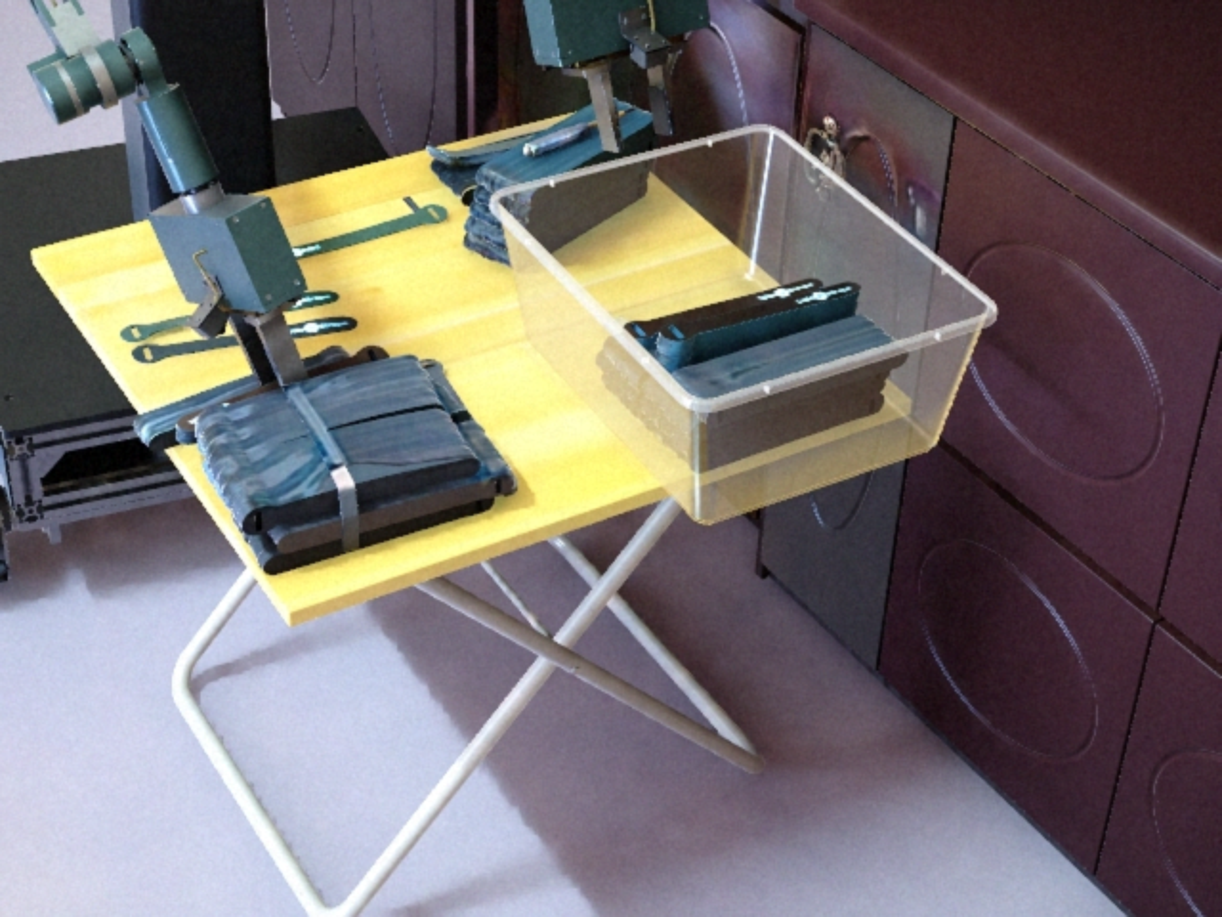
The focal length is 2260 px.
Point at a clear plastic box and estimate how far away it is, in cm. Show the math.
Position in the image: (657, 203)
Edges: (555, 370), (944, 262)
Span in pixels = √((944 − 555)² + (370 − 262)²) = 404 px
True span ≈ 34.7 cm
Distance = focal length × true span ÷ span in pixels = 2260 × 34.7 ÷ 404 = 194.1 cm
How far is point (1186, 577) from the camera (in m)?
1.94
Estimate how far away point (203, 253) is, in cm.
183.1
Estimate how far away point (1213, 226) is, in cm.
180.5
